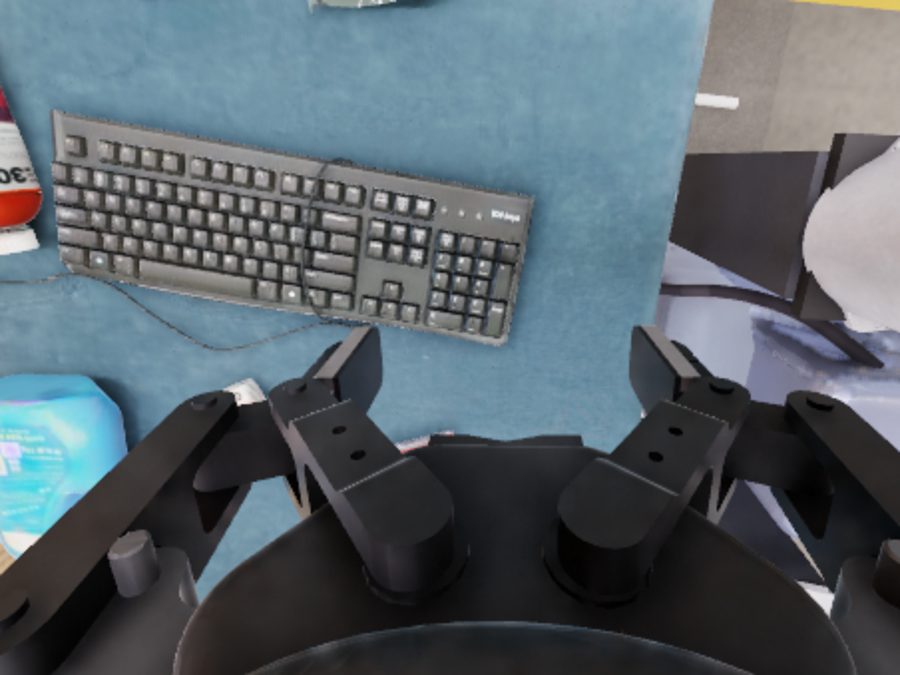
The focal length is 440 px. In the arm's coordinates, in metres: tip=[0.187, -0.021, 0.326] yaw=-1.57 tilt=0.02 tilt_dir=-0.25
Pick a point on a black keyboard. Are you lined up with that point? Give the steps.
Black keyboard: at (198, 231)
Going straight down, the gripper lands at: (503, 230)
Gap right in the image ≈ -0.282 m
Gap up in the image ≈ 0.004 m
Image right, in the arm's axes = (cos(yaw), sin(yaw)) = (cos(-1.57), sin(-1.57)) = (0.001, -1.000)
Image up, in the arm's axes = (-sin(yaw), cos(yaw)) = (1.000, 0.001)
Move = gap right × image right + gap up × image up = -0.282 × (0.001, -1.000) + 0.004 × (1.000, 0.001) = (0.004, 0.282) m
New position = tip + move = (0.187, -0.021) + (0.004, 0.282) = (0.191, 0.261) m
Length of the move = √(0.004² + 0.282²) = 0.282 m
Lined up (within 0.02 m)? 0.282 ≥ 0.02, so no
